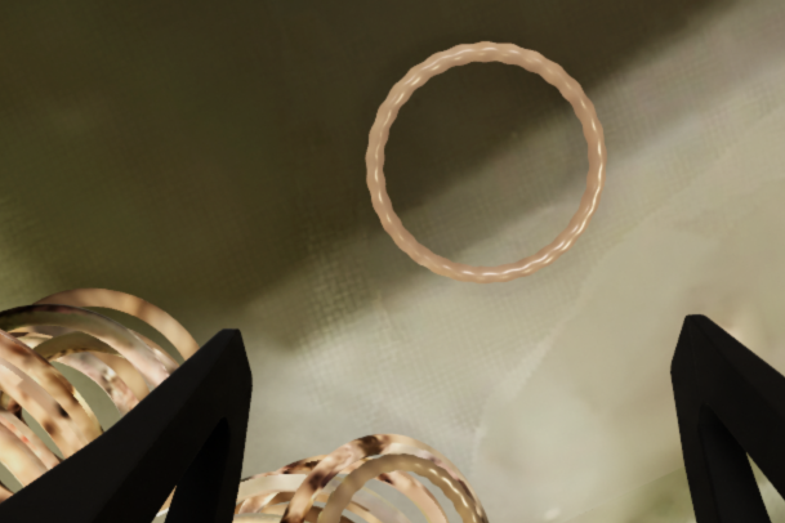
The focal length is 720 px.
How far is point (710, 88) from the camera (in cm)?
16.8
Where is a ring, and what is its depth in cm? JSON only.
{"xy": [16, 456], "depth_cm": 13.1}
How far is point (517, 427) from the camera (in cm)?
19.3
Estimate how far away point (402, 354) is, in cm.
18.8
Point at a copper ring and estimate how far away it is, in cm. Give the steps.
Location: (482, 50)
Endpoints: (486, 41), (486, 283)
Size in pixels = 283 - 41 = 242 px
Physical size ≈ 5.5 cm
Depth = focal length × physical size / size in pixels = 720 × 5.5 / 242 = 16.4 cm
